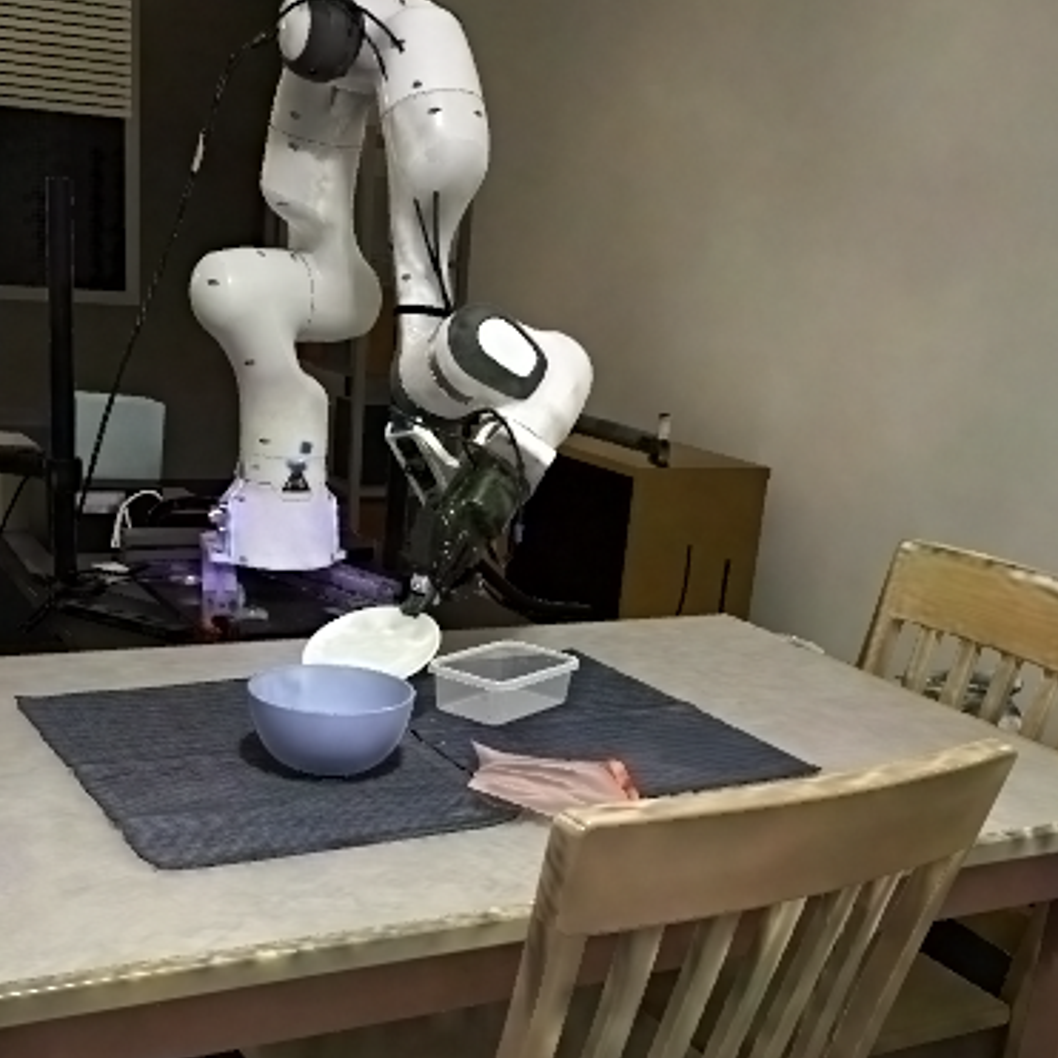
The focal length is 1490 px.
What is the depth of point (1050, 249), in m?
2.54
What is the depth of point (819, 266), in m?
3.08
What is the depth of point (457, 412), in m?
1.60
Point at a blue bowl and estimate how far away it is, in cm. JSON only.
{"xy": [326, 705], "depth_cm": 140.1}
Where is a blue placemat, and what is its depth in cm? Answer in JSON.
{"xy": [178, 779], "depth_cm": 129.2}
